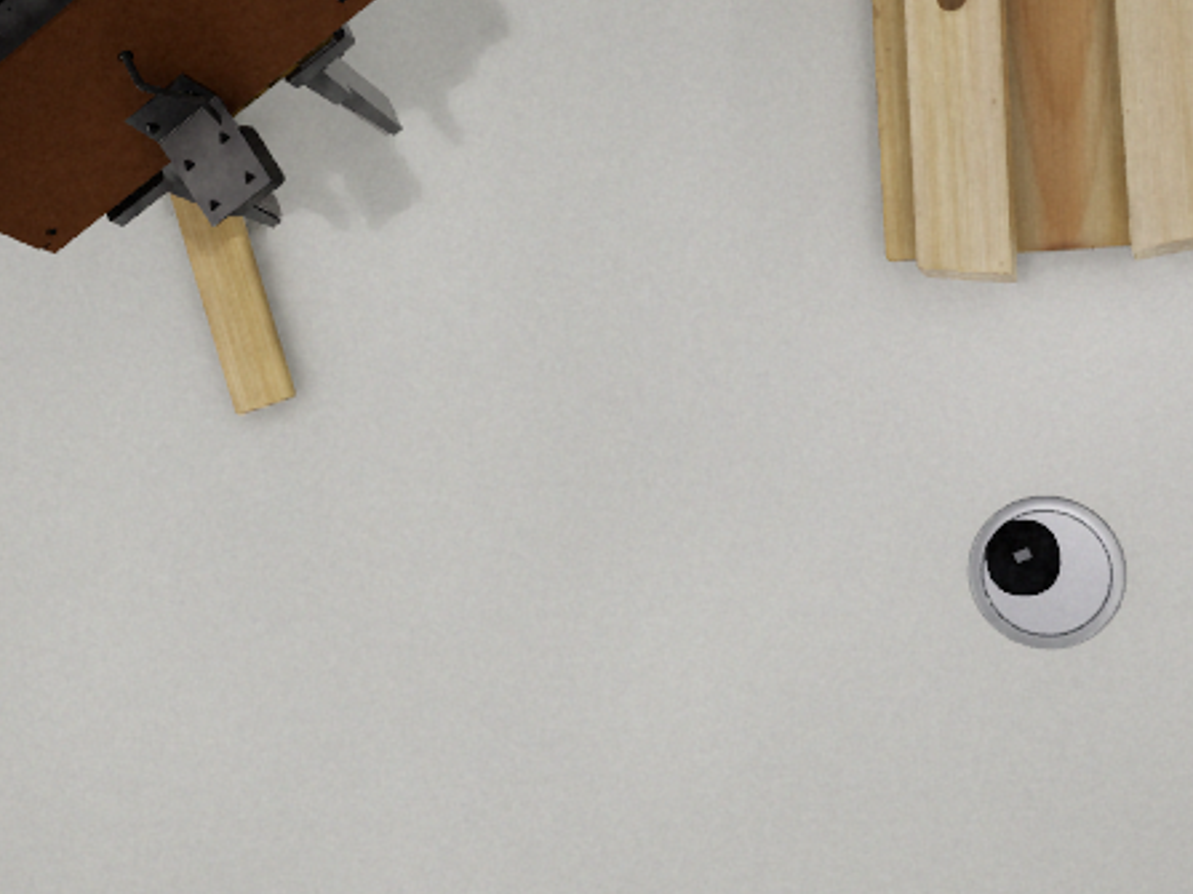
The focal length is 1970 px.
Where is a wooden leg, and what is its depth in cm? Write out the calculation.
Location: (975, 78)
Edge pixels: (908, 73), (1008, 69)
Apparent size = sqrt((1008 - 908)^2 + (73 - 69)^2) = 100 px
Actual size: about 3.5 cm
Distance = focal length * actual size / apparent size = 1970 * 3.5 / 100 = 69.0 cm
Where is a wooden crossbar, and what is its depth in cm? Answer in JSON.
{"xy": [257, 358], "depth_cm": 84.3}
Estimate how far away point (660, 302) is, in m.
0.794
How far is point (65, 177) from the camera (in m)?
0.666
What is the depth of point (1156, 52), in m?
0.679
